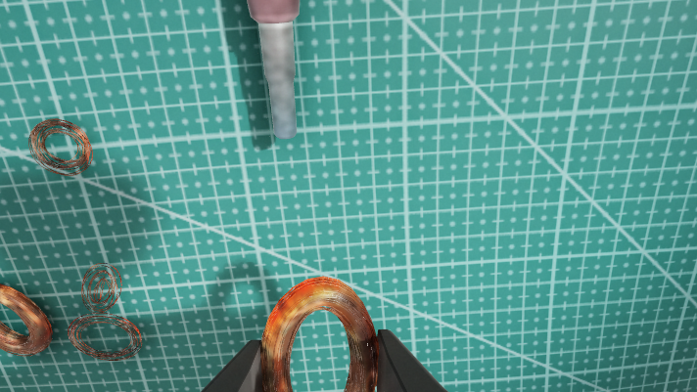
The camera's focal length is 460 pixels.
Question: distance the little copper coil at (84, 158) and the small copper coil at (23, 304)
Answer: 0.058 m

Question: distance point (363, 288) and the copper wound motor rotor at (262, 10)
Answer: 0.099 m

Question: distance point (32, 5) and point (165, 87)
Answer: 0.039 m

Question: distance point (131, 213) and point (518, 317)
Answer: 0.140 m

Question: distance point (385, 51) and point (58, 87)
Answer: 0.096 m

Question: In this picture, how far from the camera is the small copper coil at (23, 304)?
Answer: 0.155 m

Question: Could you estimate how far the little copper coil at (84, 158) is from the camera?
Answer: 0.141 m

Question: Need the closer of the copper wound motor rotor at (262, 10) and point (131, 213) to the camera.
Answer: the copper wound motor rotor at (262, 10)

